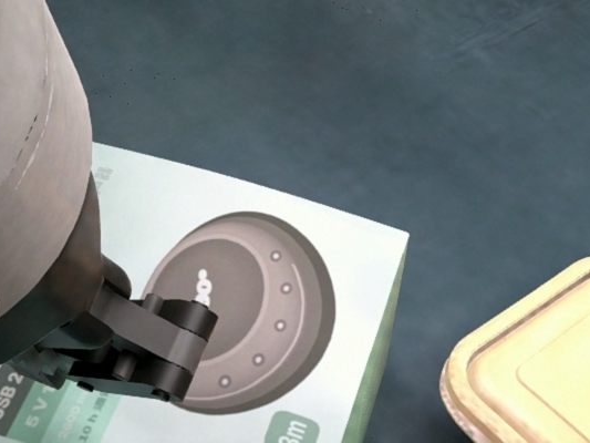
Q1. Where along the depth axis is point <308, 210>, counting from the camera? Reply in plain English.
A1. Around 0.577 metres.

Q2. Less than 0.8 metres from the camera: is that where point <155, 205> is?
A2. yes

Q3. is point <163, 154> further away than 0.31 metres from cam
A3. yes

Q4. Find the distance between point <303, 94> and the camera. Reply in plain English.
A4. That's 0.769 metres.

